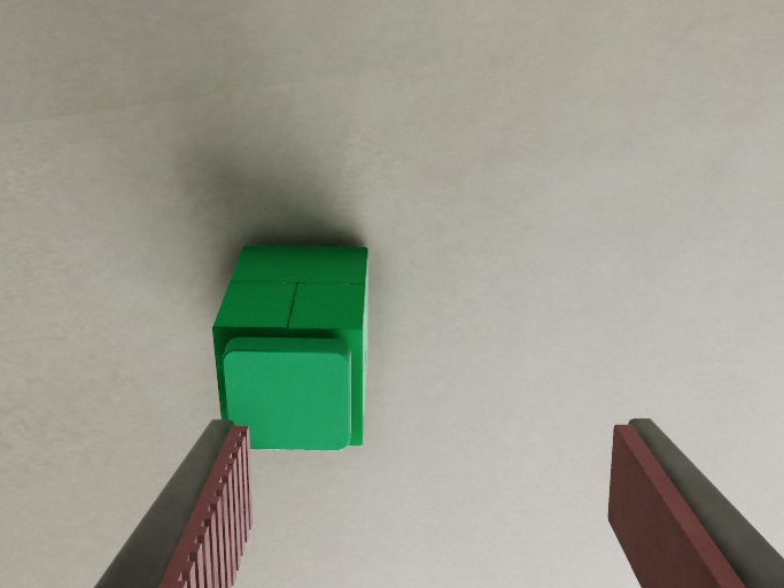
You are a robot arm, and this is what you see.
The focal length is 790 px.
I want to touch the green cube at <297, 374>. How should I move, in my own frame? Measure in mm.

left: 27mm, up: 10mm and forward: 17mm

Does the extended centerline of the gripper come within 44mm of pixel <474, 79>? Return a boolean.

false

Q: fingertip offset to pixel <46, 225> in gripper frame? Measure in mm.

left: 93mm, up: 34mm and forward: 56mm

Give the distance from the end effector fingertips to pixel <5, 159>. Measure in mm.

123mm

In the direction the gripper is pointing, how far off is pixel <474, 79>? Measure in mm.

46mm

